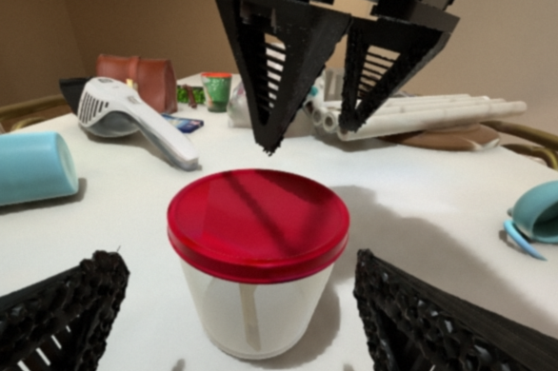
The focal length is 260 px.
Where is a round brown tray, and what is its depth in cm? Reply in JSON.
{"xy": [452, 139], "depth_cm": 51.8}
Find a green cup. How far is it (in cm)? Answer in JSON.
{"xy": [214, 88], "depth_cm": 69.5}
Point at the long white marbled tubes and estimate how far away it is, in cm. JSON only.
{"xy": [436, 119], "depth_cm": 53.4}
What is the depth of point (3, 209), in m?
0.288
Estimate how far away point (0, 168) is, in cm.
25.8
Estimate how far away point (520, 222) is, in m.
0.267
